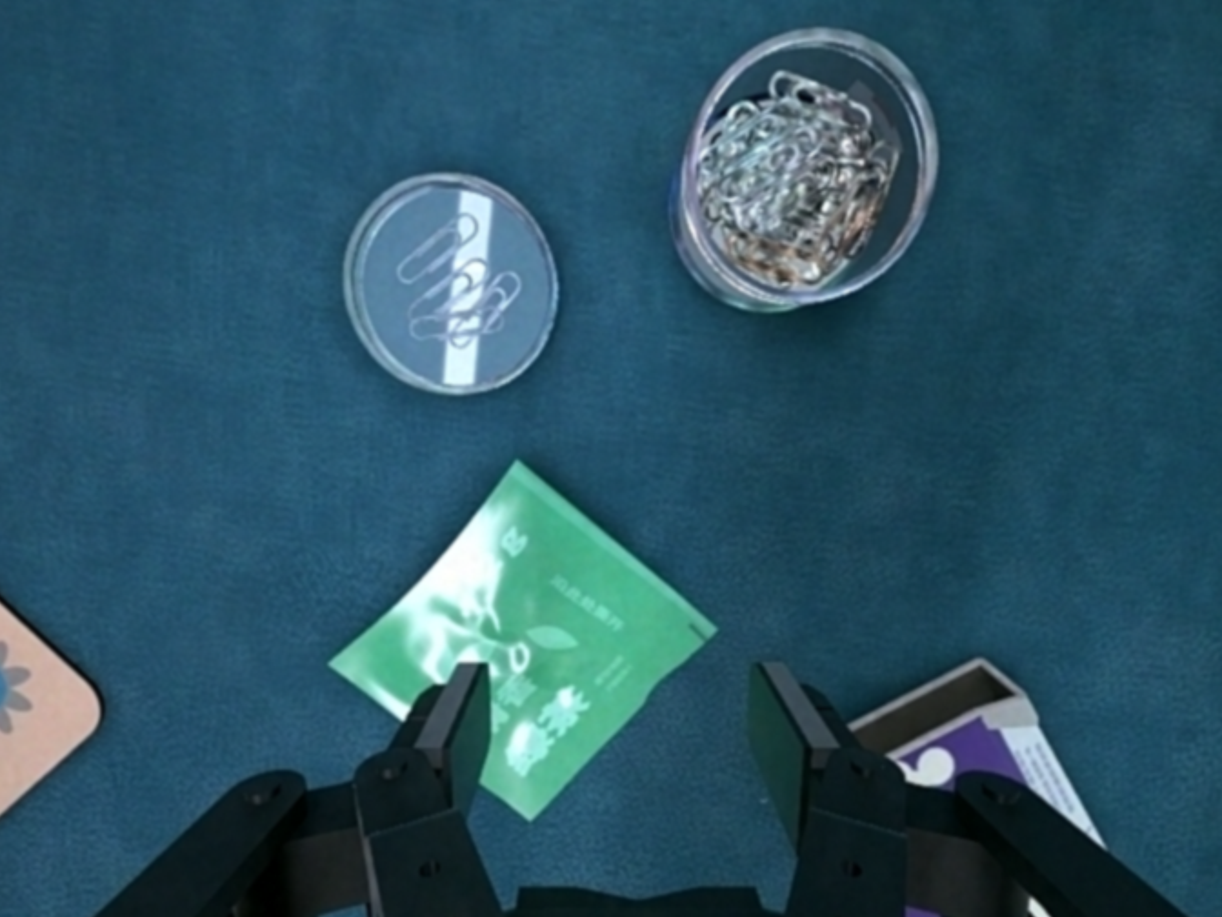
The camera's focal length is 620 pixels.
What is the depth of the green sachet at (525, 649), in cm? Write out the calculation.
Physical span ≈ 8.5 cm
Endpoints: (434, 564), (616, 733)
Apparent span = √((616 − 434)² + (733 − 564)²) = 248 px
Depth = focal length × physical span ÷ apparent span = 620 × 8.5 ÷ 248 = 21.2 cm
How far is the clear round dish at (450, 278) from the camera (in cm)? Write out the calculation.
Physical span ≈ 6.0 cm
Endpoints: (450, 173), (450, 394)
Apparent span = 394 − 173 = 221 px
Depth = focal length × physical span ÷ apparent span = 620 × 6.0 ÷ 221 = 16.8 cm
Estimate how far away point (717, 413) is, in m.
0.192
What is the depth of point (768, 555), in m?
0.201
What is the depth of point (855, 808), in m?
0.093
